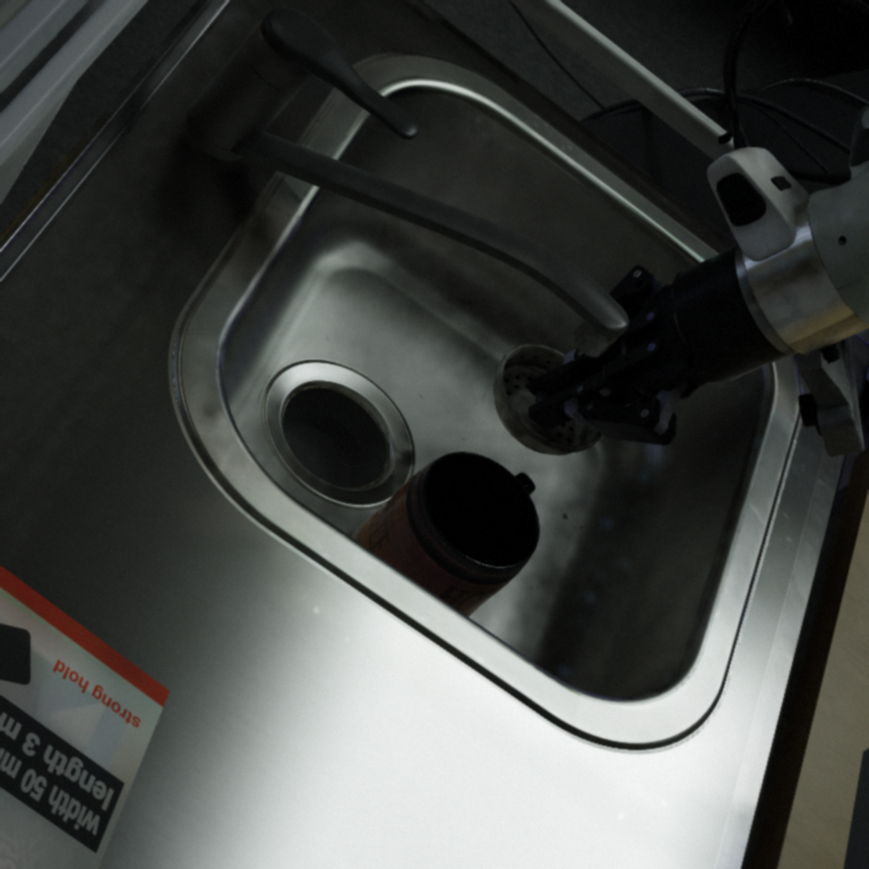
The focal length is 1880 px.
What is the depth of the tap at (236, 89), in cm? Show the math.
True size ≈ 4.4 cm
Edges: (217, 72), (272, 121)
Size in pixels = √((272 - 217)² + (121 - 72)²) = 74 px
Depth = focal length · true size / size in pixels = 1880 · 4.4 / 74 = 111.8 cm
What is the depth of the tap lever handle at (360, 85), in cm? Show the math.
True size ≈ 11.1 cm
Edges: (265, 14), (418, 129)
Size in pixels = √((418 - 265)² + (129 - 14)²) = 191 px
Depth = focal length · true size / size in pixels = 1880 · 11.1 / 191 = 109.3 cm
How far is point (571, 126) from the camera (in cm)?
137.1
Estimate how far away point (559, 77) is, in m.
3.035
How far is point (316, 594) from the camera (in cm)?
102.1
